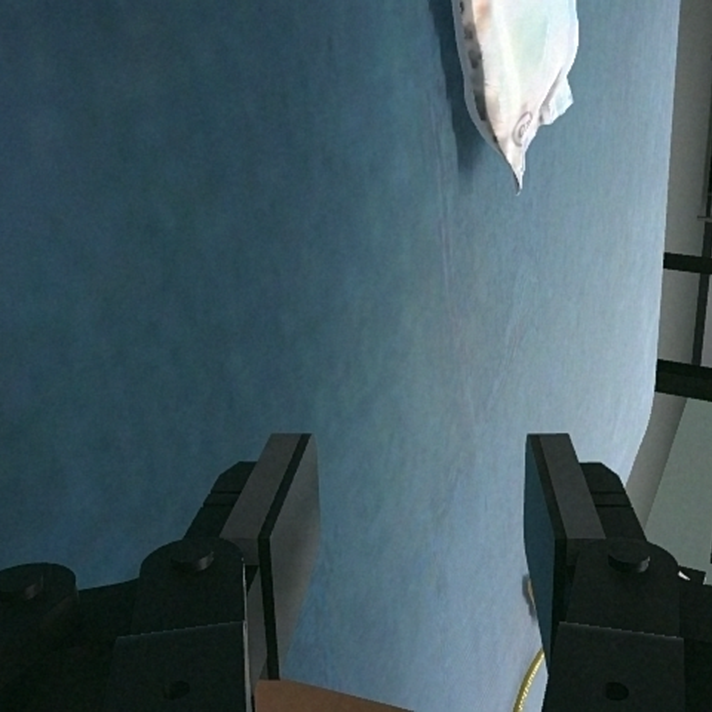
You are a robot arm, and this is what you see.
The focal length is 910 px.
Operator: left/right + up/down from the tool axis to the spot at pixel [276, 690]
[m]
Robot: Left: 0.051 m; down: 0.125 m
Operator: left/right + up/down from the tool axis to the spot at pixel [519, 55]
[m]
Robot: Right: 0.032 m; up: 0.068 m
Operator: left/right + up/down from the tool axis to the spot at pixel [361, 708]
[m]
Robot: Left: 0.023 m; down: 0.125 m
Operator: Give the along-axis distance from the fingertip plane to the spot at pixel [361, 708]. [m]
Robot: Approx. 0.100 m
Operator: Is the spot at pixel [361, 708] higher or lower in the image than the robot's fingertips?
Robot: Lower
